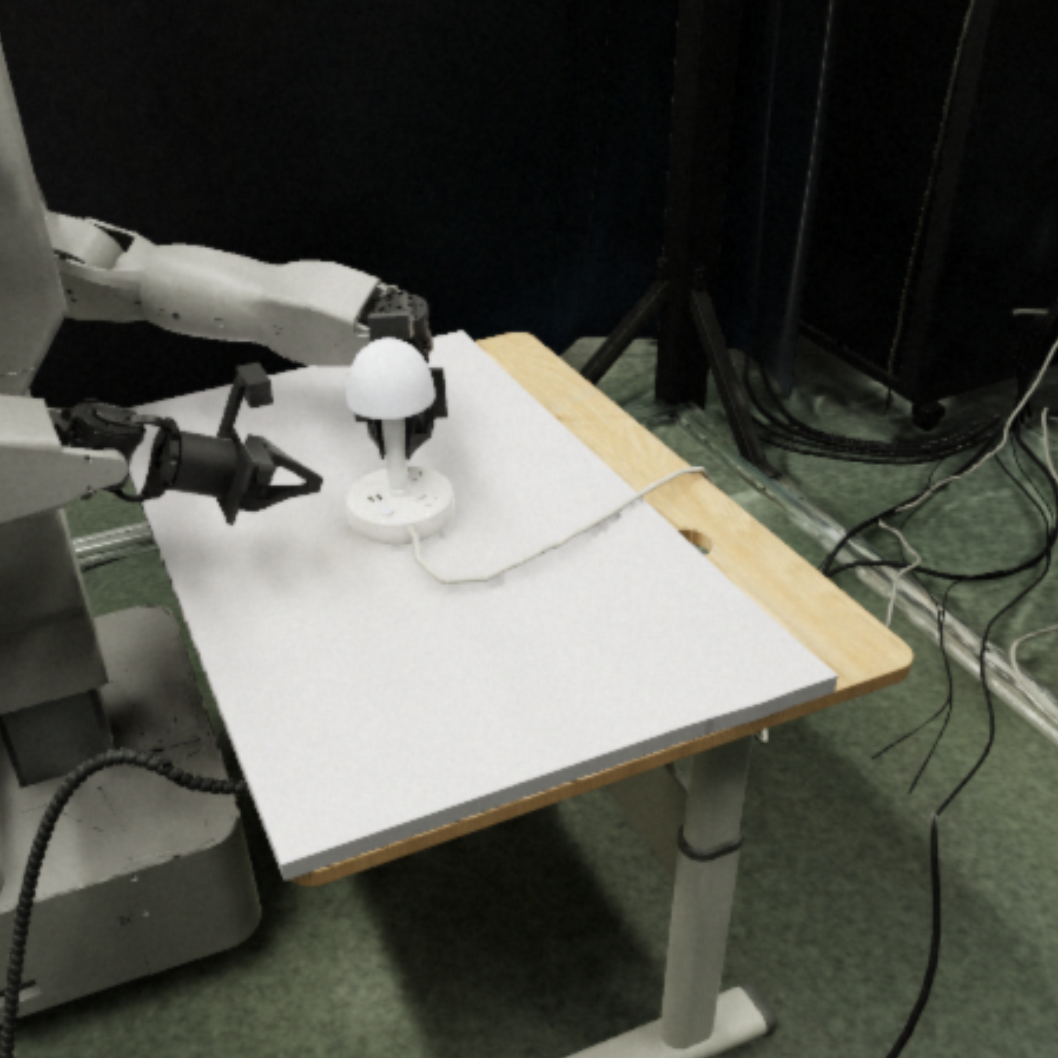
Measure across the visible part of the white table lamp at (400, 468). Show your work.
Actual span ≈ 20.9 cm
Endpoints: (400, 339), (400, 544)
Apparent span = 544 - 339 = 205 px
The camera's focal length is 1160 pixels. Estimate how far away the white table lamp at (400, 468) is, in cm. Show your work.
Distance = focal length · actual span / apparent span = 1160 · 20.9 / 205 = 118.3 cm
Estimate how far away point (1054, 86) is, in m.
2.09
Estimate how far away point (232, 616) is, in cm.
112.5
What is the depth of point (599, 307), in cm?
256.0
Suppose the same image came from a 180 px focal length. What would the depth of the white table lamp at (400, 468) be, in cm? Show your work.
Distance = focal length · actual span / apparent span = 180 · 20.9 / 205 = 18.4 cm
